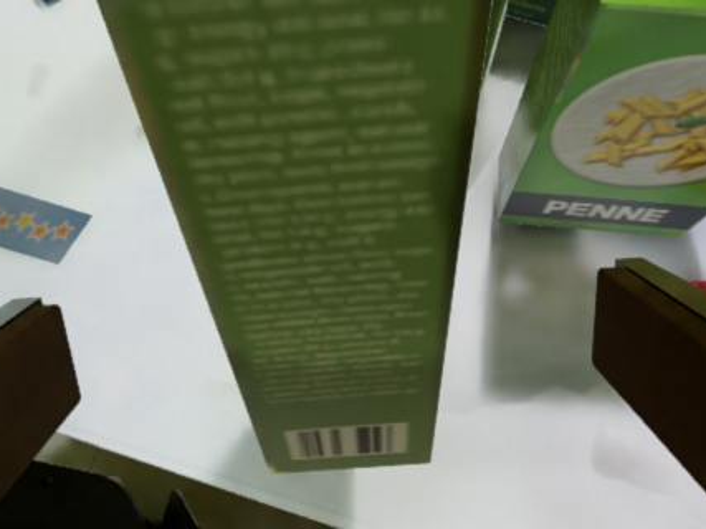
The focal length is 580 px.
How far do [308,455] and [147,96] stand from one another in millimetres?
99

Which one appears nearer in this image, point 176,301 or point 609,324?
point 609,324

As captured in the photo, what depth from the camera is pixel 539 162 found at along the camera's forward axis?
245mm

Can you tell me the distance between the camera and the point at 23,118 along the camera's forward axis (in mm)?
335

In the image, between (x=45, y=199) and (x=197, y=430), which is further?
(x=45, y=199)

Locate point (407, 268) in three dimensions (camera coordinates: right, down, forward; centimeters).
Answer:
(0.8, 0.1, 8.5)

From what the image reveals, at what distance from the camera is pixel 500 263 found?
0.293m

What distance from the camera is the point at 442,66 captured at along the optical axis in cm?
6.0

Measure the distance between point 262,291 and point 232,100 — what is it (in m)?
0.034

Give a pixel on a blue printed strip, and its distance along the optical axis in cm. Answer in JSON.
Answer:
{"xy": [38, 228], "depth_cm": 30.7}

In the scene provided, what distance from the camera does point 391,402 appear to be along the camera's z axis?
11.8 centimetres

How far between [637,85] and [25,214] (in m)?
0.294

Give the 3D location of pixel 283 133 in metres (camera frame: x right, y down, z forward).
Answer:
(-0.008, -0.015, 0.065)

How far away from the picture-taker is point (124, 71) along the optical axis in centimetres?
5.8

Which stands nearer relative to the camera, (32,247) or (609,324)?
(609,324)

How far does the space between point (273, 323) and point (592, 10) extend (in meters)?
0.143

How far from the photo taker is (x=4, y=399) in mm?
66

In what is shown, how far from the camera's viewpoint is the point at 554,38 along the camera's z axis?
214mm
